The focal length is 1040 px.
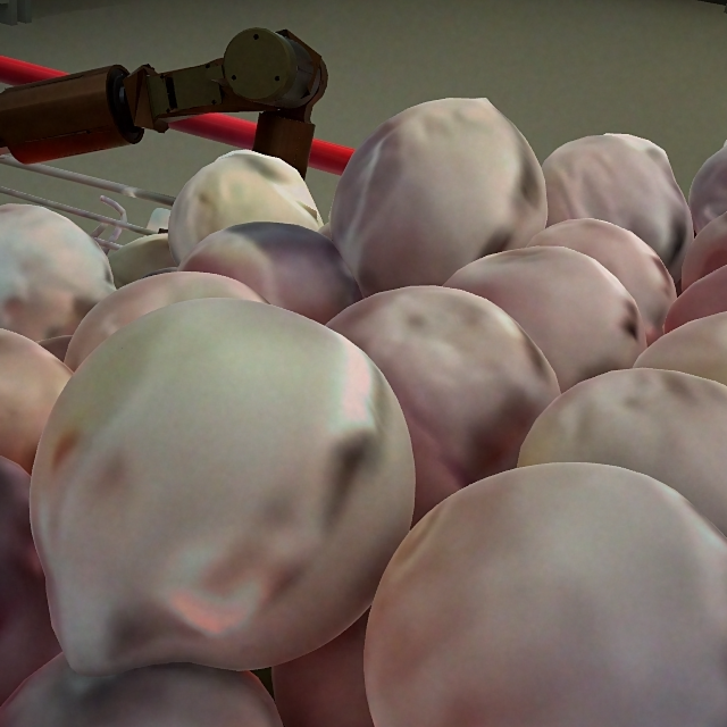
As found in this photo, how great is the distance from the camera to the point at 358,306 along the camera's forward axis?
0.342 meters

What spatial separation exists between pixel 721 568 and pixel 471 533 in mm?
52

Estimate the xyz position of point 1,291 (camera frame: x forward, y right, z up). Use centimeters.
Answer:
(50.3, -17.5, 3.5)

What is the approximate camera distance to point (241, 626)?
245mm

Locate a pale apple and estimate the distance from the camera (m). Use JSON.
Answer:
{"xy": [268, 526], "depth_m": 0.237}

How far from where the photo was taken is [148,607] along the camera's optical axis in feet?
0.802

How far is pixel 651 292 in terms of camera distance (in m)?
0.451

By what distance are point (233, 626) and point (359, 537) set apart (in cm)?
3.6

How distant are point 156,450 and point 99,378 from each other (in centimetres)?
3.0

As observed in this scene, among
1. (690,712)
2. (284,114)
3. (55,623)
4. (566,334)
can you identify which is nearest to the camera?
(690,712)

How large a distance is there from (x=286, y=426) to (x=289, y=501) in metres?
0.017

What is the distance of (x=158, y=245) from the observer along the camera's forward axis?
2.017 ft

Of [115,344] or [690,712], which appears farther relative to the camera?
[115,344]

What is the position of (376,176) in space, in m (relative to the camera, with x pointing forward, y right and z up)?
(0.465, 0.006, 0.083)

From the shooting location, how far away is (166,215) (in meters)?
1.169

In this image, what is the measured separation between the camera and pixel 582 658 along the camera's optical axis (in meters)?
0.198

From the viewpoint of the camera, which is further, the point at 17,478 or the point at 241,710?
the point at 17,478

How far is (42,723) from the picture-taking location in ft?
0.810
